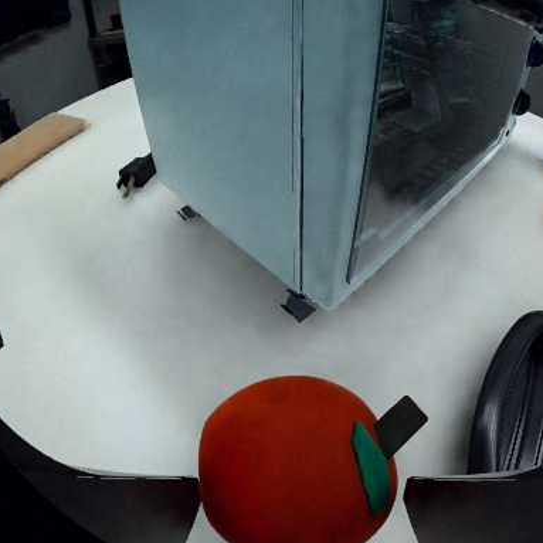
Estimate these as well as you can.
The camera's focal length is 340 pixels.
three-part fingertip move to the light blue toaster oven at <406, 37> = Right: 1.3 inches, up: 6.0 inches, forward: 0.4 inches.
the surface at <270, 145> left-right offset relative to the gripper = Left: 0.5 inches.
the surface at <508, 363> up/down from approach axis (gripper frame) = Up: 0.9 inches.
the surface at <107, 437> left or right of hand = Left.
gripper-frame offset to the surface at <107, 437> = Left: 4.3 inches, down: 0.9 inches, forward: 1.8 inches.
